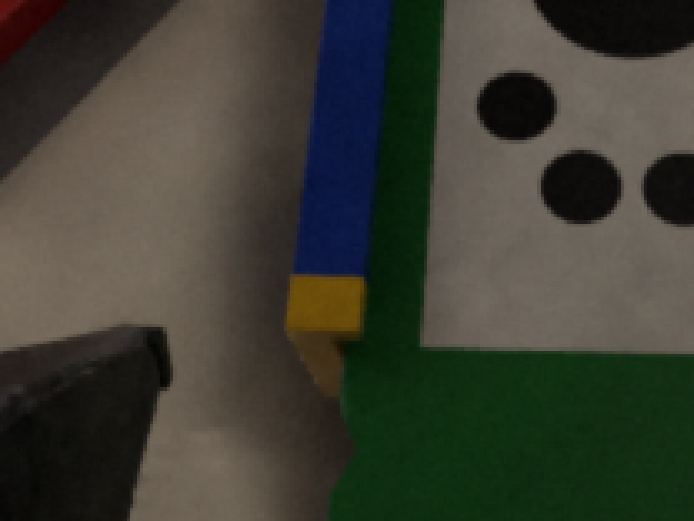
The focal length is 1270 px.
please estimate depth for the spot at pixel (218, 432)
I need it in centimeters. 15.3
At what distance from the camera does the spot at pixel (121, 352) appear, in centimeters? 10.3
Is the spot at pixel (305, 98) out past 10 centimetres from the camera? yep
distance from camera to the spot at pixel (615, 202), in centimeters? 13.5
how far away is the spot at pixel (378, 85) from the camera in this shot
I need it in centimeters. 14.0
Depth of the spot at pixel (512, 55) from the viewer, in centimeters? 14.4
